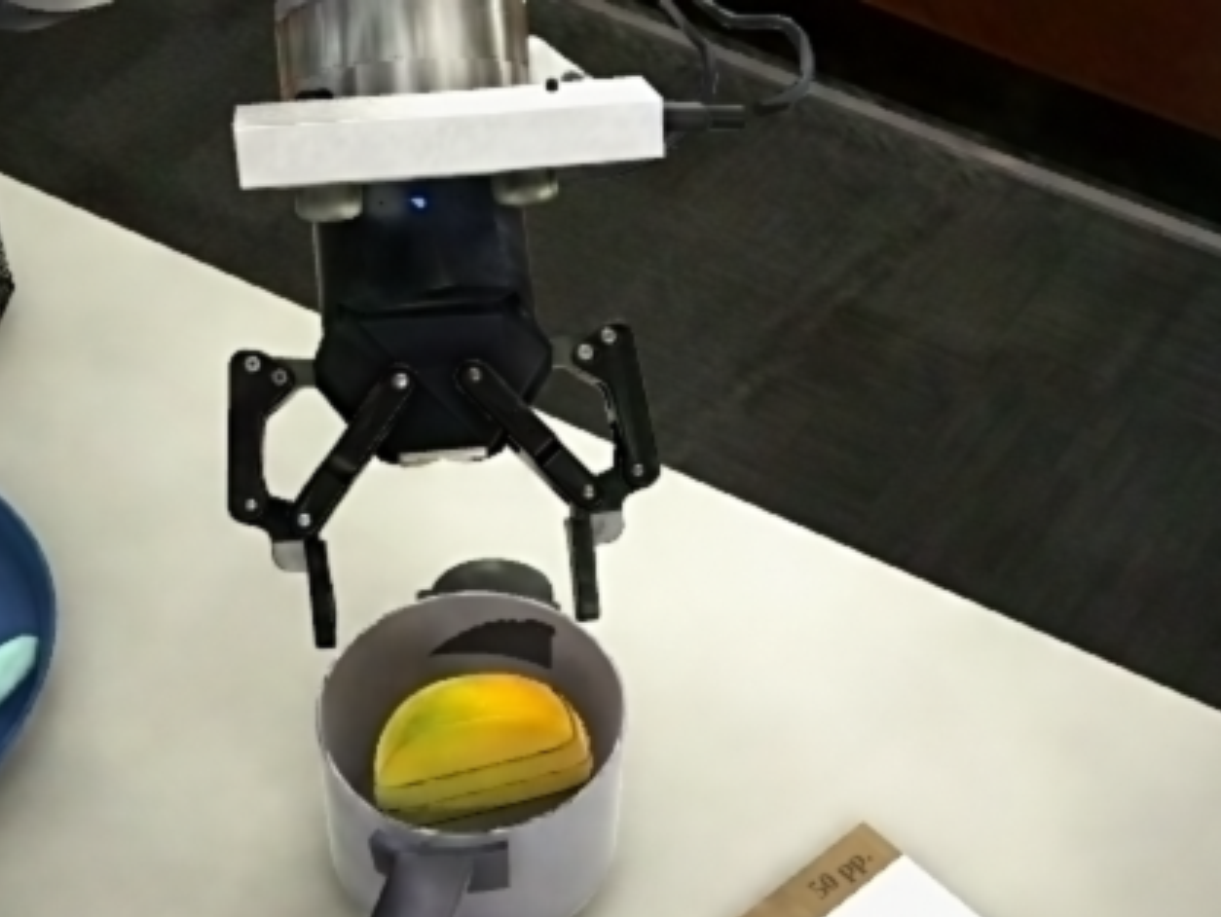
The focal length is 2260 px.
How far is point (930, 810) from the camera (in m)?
0.935
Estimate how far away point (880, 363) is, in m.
2.691
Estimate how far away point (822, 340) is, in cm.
271.5
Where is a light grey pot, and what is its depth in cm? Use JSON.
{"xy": [489, 909], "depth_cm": 85.4}
